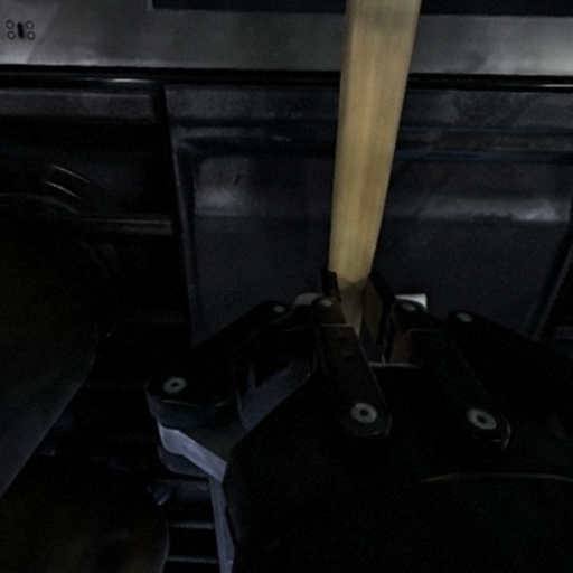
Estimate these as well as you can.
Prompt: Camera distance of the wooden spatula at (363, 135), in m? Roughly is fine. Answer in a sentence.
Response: I'd say 0.13 meters.

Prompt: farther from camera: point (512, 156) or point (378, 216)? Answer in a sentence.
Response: The farther one is point (512, 156).

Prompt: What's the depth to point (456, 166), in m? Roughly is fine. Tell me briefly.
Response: 0.18 meters from the camera.

